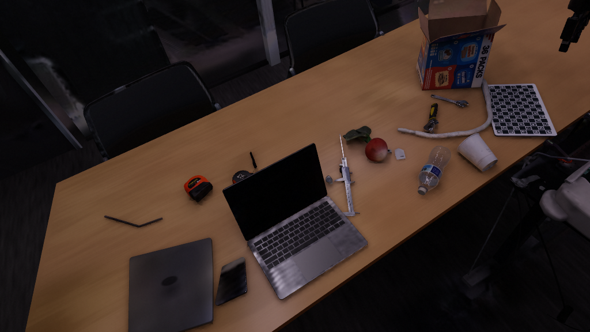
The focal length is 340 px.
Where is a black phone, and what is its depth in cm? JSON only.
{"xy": [227, 285], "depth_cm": 98.7}
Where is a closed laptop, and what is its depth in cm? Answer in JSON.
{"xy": [174, 295], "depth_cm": 97.5}
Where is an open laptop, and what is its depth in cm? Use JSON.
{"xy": [301, 243], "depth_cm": 104.4}
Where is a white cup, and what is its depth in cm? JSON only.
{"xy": [477, 149], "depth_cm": 114.2}
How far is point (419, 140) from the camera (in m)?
1.282
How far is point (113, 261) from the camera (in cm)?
108.0
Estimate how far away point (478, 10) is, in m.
1.375
